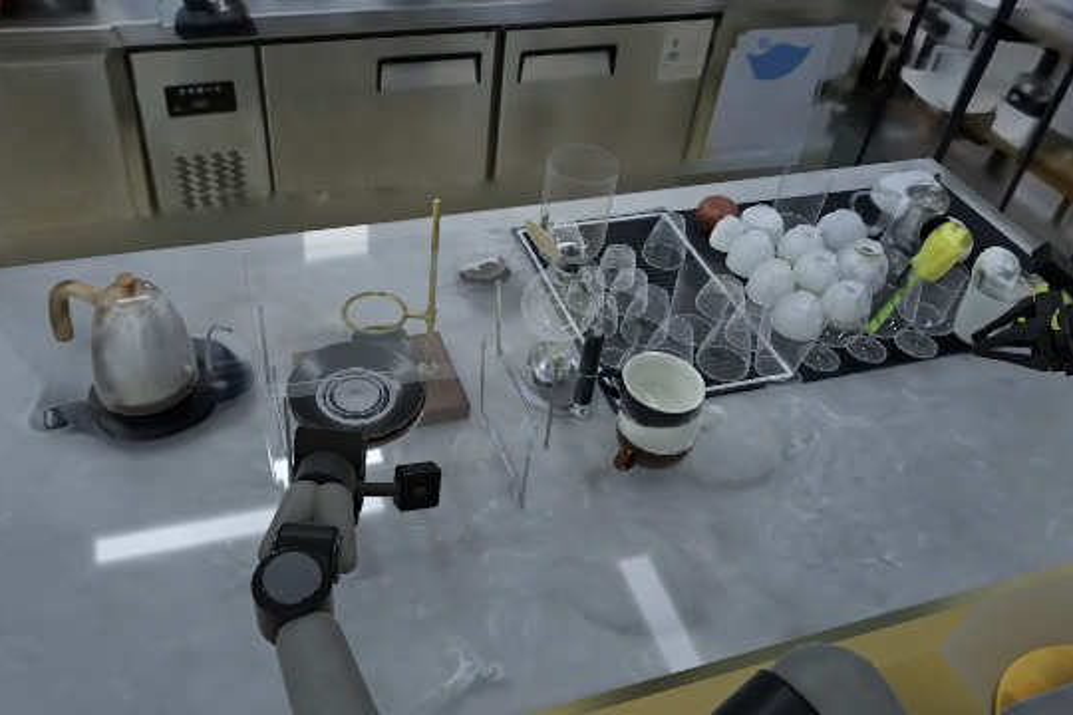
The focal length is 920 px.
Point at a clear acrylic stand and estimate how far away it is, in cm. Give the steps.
Location: (332, 332)
Opposite edges: (256, 369), (566, 330)
Size in the image = √((566 - 256)² + (369 - 330)²) = 312 px
Physical size ≈ 32.7 cm
Depth = focal length · physical size / size in the image = 920 · 32.7 / 312 = 96.4 cm
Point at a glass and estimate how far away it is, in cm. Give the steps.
Location: (775, 358)
Opposite edges: (774, 381), (810, 274)
Size in the image = √((810 - 774)² + (381 - 274)²) = 113 px
Physical size ≈ 16.3 cm
Depth = focal length · physical size / size in the image = 920 · 16.3 / 113 = 132.7 cm
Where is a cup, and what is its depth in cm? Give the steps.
Location: (644, 374)
Opposite edges: (628, 360), (690, 418)
Size in the image = √((690 - 628)² + (418 - 360)²) = 85 px
Physical size ≈ 10.8 cm
Depth = focal length · physical size / size in the image = 920 · 10.8 / 85 = 116.9 cm
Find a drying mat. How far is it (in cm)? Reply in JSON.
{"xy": [845, 366], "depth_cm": 139.2}
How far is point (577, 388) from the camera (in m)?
1.248
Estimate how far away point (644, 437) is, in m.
1.149
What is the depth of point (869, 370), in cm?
139.8
